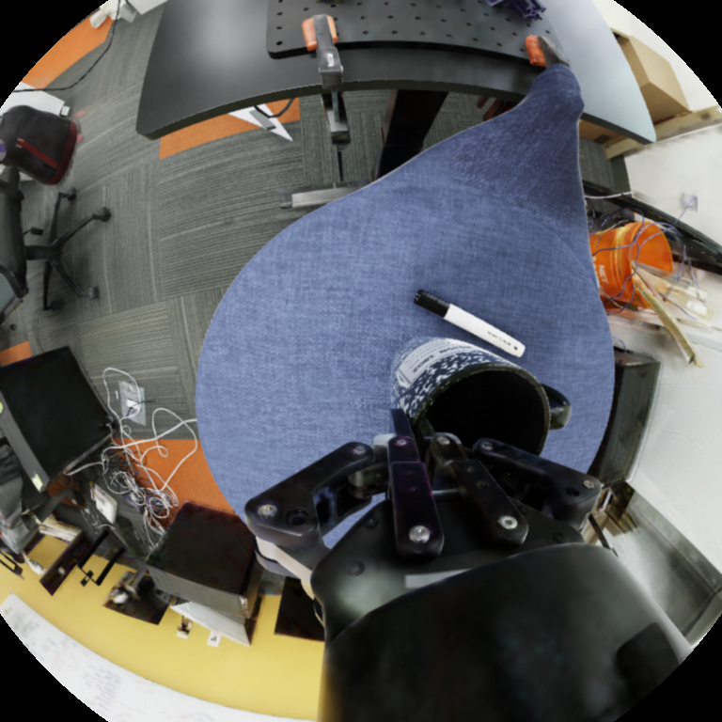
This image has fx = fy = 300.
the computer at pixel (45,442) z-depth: 27.9 inches.
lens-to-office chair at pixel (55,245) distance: 30.6 inches.
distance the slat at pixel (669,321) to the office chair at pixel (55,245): 88.8 inches.
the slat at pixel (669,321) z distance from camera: 20.9 inches.
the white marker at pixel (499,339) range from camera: 12.2 inches.
